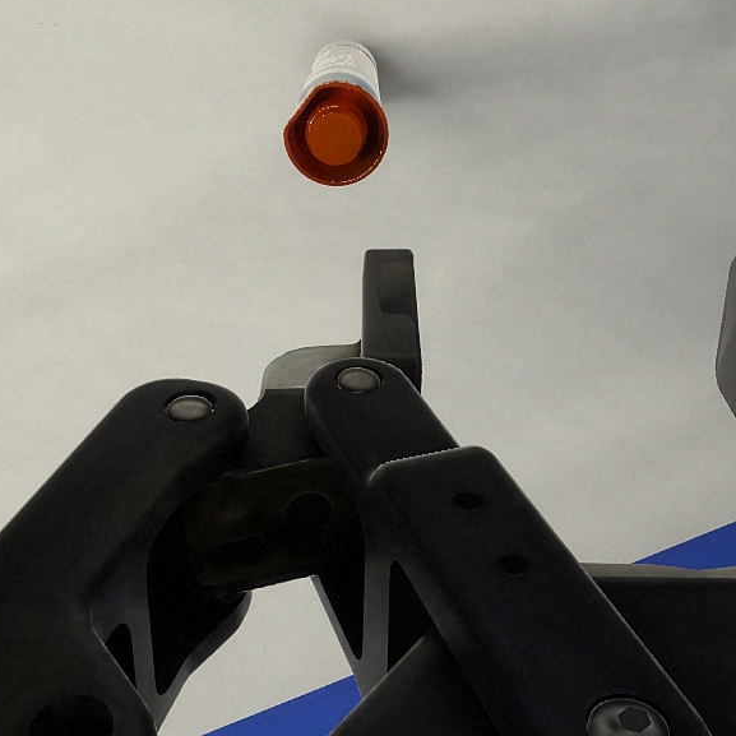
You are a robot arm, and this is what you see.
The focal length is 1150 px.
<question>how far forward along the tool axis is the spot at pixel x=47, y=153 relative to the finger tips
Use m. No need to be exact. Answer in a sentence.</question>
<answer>The spot at pixel x=47, y=153 lies ahead of the gripper tips, along the gripper axis, by 0.15 meters.</answer>
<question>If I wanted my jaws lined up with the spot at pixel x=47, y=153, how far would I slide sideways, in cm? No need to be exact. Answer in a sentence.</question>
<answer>The side offset from the fingertips to the spot at pixel x=47, y=153 works out to 12 centimeters to the left.</answer>
